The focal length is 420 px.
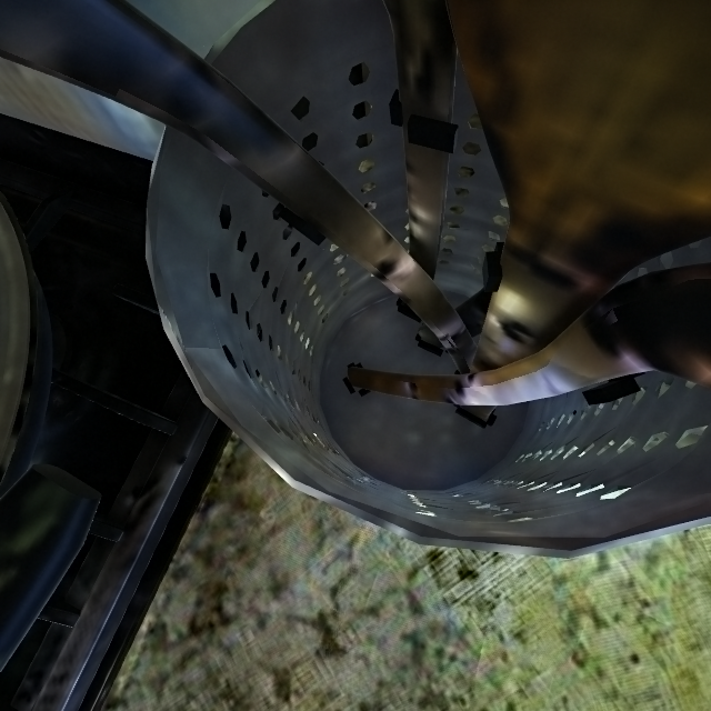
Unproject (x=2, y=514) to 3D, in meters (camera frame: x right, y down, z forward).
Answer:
(-0.092, 0.042, 0.110)

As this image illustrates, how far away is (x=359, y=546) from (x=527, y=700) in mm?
104

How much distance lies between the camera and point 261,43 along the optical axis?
0.297ft

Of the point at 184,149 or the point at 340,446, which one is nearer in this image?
the point at 184,149

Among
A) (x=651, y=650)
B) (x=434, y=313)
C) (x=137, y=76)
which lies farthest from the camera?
(x=651, y=650)

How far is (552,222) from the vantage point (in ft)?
0.234

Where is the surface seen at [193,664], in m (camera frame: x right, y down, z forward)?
(-0.083, 0.159, 0.215)

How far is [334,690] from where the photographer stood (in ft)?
0.678

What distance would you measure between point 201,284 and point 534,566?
21.4 centimetres

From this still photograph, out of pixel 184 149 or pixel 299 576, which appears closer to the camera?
pixel 184 149

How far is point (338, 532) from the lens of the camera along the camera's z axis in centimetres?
22.6

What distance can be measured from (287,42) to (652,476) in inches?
4.66

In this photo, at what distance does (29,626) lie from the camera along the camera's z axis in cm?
10.9

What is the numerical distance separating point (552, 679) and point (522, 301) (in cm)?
20.4

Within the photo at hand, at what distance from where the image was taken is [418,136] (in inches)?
4.22

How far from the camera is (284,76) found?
10.1 cm

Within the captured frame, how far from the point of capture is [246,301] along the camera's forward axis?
0.121 meters

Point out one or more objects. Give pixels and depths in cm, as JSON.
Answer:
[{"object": "dark kitchen utensil", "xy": [56, 43], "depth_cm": 5.6}, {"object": "stove", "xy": [160, 467], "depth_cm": 22.1}, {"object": "cooking utensil", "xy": [597, 344], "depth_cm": 7.7}, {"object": "silver utensil holder", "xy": [419, 467], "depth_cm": 23.0}]
